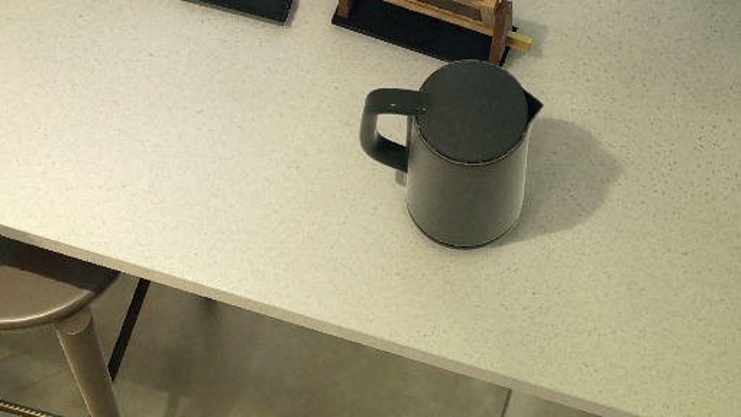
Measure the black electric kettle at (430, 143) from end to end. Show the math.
True span ≈ 19.1 cm
Edge pixels: (358, 128), (526, 165)
Span in pixels = √((526 − 358)² + (165 − 128)²) = 172 px
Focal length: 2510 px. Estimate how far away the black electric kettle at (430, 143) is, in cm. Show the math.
Depth = focal length × true span / span in pixels = 2510 × 19.1 / 172 = 278.7 cm
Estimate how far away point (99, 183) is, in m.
2.969
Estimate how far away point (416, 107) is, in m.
2.742
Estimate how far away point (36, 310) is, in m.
3.107
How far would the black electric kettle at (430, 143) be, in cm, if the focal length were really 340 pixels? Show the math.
Depth = focal length × true span / span in pixels = 340 × 19.1 / 172 = 37.8 cm
